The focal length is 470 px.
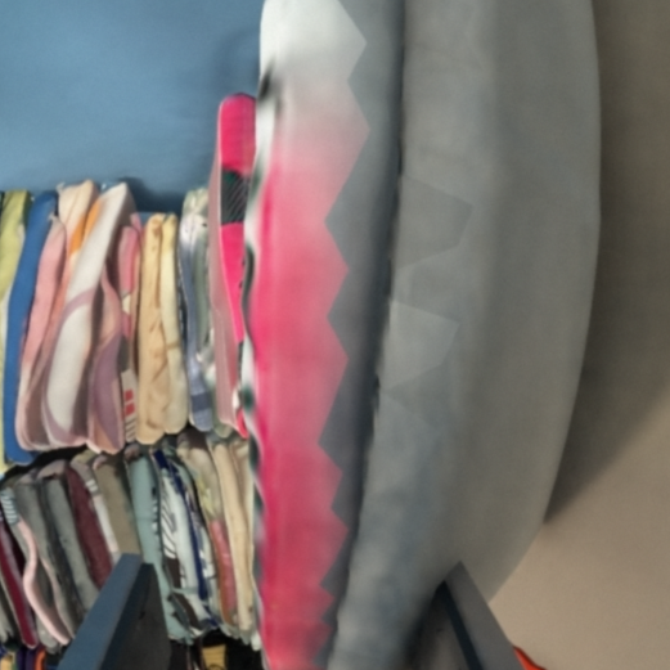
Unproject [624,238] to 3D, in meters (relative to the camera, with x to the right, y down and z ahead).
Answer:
(0.083, -0.029, 0.118)

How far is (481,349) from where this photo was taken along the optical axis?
0.187 ft

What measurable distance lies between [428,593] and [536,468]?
0.168 ft

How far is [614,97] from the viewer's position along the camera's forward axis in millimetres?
113

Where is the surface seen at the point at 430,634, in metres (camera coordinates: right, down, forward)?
(0.017, 0.048, 0.066)

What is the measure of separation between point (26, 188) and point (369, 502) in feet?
1.989

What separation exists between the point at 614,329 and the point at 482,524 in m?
0.080

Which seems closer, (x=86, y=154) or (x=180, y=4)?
(x=180, y=4)

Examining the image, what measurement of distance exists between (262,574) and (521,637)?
0.481 feet

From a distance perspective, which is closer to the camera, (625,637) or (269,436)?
(269,436)

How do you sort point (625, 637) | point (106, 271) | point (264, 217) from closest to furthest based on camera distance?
point (264, 217) < point (625, 637) < point (106, 271)

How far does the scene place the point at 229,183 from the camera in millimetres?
297

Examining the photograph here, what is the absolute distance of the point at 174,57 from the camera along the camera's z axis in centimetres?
30.9

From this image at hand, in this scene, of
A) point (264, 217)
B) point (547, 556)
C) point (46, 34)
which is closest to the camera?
point (264, 217)

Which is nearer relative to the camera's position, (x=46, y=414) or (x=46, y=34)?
(x=46, y=34)

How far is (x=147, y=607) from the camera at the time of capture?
2.46 inches

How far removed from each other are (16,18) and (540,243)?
1.125 feet

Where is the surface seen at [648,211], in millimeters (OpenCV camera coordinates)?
(86, -35, 109)

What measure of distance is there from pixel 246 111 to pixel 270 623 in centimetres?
31.8

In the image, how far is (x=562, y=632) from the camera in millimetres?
131

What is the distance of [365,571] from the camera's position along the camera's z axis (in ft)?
0.191

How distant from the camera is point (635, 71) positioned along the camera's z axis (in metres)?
0.103

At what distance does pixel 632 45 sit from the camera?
0.102 meters
